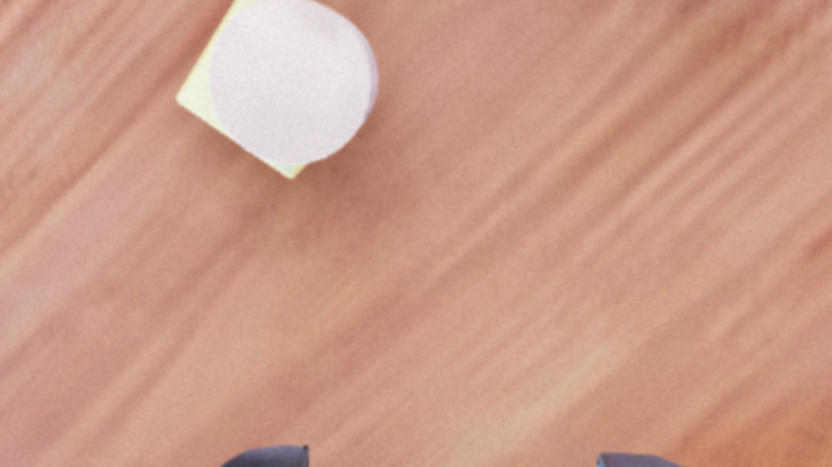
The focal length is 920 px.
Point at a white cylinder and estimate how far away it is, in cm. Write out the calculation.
Position in the image: (260, 92)
Opposite edges: (232, 19), (350, 138)
Size in pixels = √((350 − 232)² + (138 − 19)²) = 168 px
Physical size ≈ 2.9 cm
Distance = focal length × physical size ÷ size in pixels = 920 × 2.9 ÷ 168 = 15.9 cm
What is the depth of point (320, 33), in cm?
16.1
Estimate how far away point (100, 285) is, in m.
0.236
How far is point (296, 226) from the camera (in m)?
0.231
